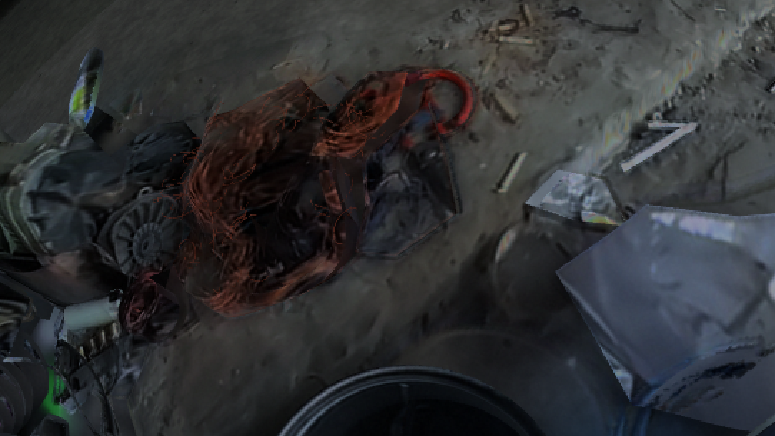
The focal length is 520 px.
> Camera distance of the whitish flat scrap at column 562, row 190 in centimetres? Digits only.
39.5
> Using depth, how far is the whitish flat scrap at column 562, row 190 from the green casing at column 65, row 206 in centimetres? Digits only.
42.9
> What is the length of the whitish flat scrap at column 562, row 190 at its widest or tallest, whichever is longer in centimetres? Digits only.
6.5
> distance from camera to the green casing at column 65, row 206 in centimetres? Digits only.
37.2
